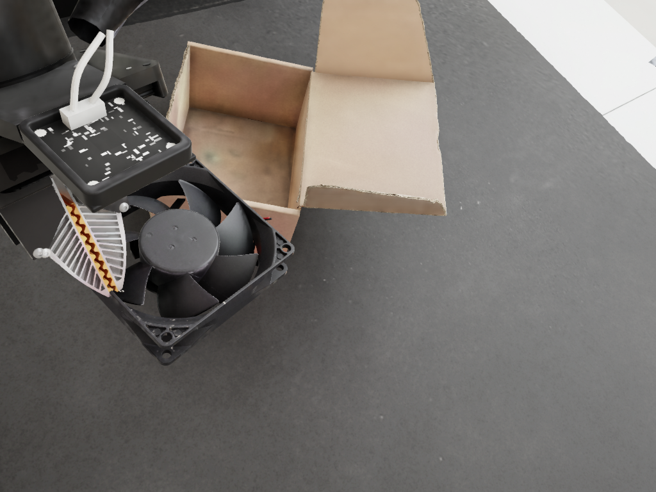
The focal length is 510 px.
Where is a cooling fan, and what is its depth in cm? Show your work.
Position in the image: (211, 267)
Opposite edges: (111, 310), (246, 203)
Size in the image = √((246 - 111)² + (310 - 203)²) = 172 px
Physical size ≈ 9.5 cm
Depth = focal length × physical size / size in the image = 510 × 9.5 / 172 = 28.2 cm
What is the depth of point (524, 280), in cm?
55.2
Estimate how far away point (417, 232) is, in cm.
55.0
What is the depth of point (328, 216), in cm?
53.3
